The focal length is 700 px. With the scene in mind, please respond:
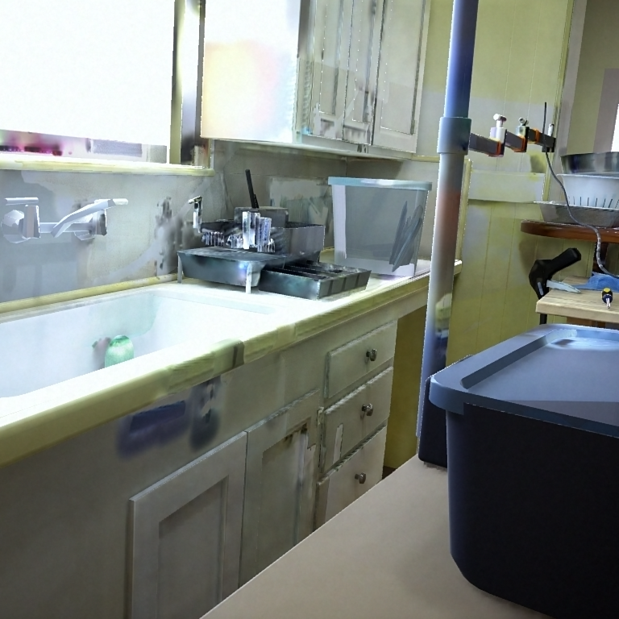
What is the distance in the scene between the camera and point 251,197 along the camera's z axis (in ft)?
5.870

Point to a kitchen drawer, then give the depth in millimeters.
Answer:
[380,341], 1785 millimeters

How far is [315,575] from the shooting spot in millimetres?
673

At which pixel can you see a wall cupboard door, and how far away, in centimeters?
(323,97), 170.0 centimeters

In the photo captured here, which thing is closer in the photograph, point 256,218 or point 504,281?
point 256,218

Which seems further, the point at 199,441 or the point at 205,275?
the point at 205,275

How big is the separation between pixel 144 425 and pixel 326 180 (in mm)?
1582

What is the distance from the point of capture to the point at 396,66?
2132 mm

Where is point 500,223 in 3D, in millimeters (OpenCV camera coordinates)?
(643, -288, 2366)

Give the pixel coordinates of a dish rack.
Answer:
(238, 247)

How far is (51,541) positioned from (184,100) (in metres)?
1.192

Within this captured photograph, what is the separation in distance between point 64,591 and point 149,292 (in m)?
0.790

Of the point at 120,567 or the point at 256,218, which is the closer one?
the point at 120,567

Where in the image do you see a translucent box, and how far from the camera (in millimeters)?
(376, 240), 1902 millimeters

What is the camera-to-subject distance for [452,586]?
67.2 cm

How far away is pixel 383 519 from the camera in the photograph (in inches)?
31.18

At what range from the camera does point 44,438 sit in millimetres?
736

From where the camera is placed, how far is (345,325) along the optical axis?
1577 millimetres

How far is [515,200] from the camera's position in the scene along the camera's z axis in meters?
2.321

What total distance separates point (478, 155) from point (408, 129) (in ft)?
0.846

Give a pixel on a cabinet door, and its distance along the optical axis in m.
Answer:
(264, 478), 1.312 m

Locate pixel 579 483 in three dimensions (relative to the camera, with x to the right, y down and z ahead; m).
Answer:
(0.230, 0.149, 0.601)
